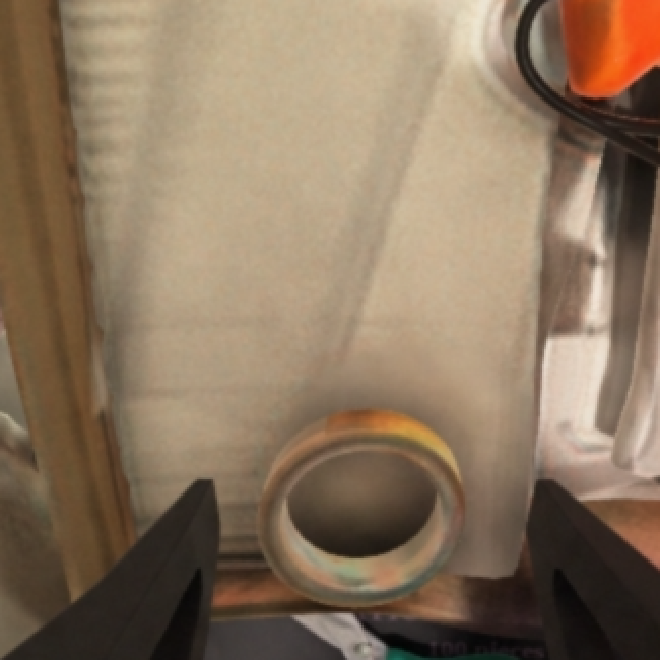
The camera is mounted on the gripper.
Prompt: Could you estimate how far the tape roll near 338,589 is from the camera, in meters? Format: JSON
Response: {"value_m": 0.122}

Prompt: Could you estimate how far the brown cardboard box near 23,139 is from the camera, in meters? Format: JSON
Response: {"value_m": 0.102}

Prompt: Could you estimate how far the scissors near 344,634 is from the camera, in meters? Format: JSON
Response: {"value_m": 0.199}

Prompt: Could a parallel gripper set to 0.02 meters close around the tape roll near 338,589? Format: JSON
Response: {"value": false}

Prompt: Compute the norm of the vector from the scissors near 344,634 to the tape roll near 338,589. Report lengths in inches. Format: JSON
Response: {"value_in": 3.6}

